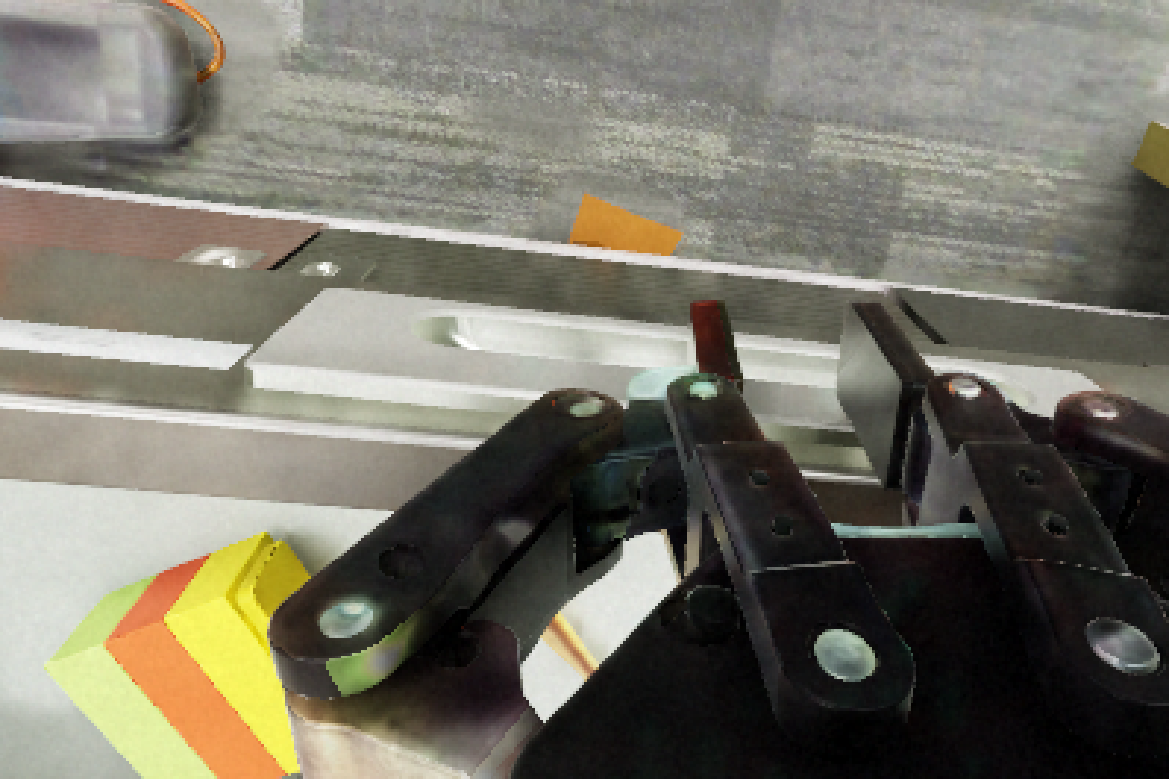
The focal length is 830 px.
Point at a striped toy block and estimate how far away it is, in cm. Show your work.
Pixel: (242, 759)
Opposite edges: (151, 582), (219, 778)
Apparent span = √((219 − 151)² + (778 − 582)²) = 207 px
Actual span ≈ 6.2 cm
Distance = focal length × actual span / apparent span = 830 × 6.2 / 207 = 24.9 cm
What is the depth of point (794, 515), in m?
0.09
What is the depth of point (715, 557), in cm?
9.4
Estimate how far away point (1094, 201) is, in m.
1.04
